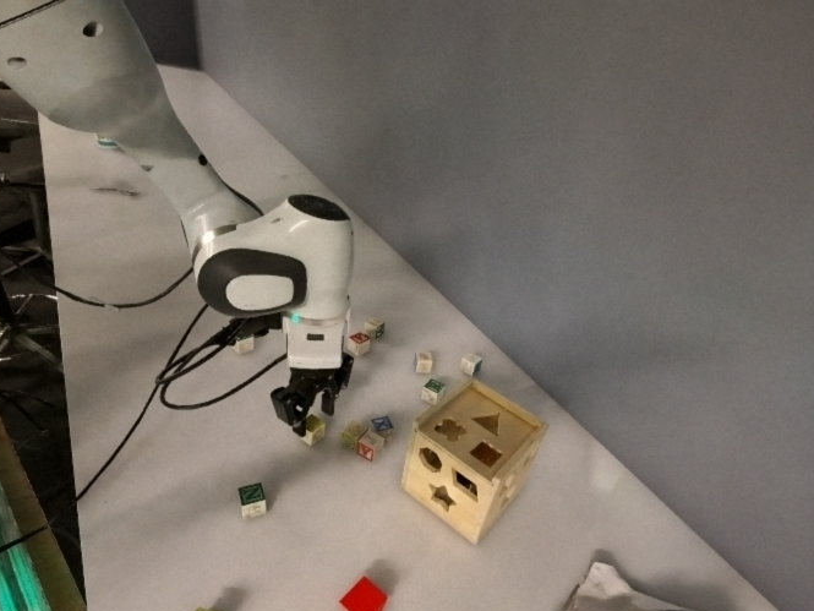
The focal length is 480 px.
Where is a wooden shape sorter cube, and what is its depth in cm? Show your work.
Pixel: (477, 405)
Edge pixels: (426, 506), (510, 400)
Size in pixels = √((510 - 426)² + (506 - 400)²) = 135 px
Real size ≈ 19.7 cm
Depth = focal length · real size / size in pixels = 480 · 19.7 / 135 = 70.0 cm
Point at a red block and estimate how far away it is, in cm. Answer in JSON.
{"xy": [358, 603], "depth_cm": 54.6}
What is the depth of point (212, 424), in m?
0.75
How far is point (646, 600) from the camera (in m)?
0.62
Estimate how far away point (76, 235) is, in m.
1.11
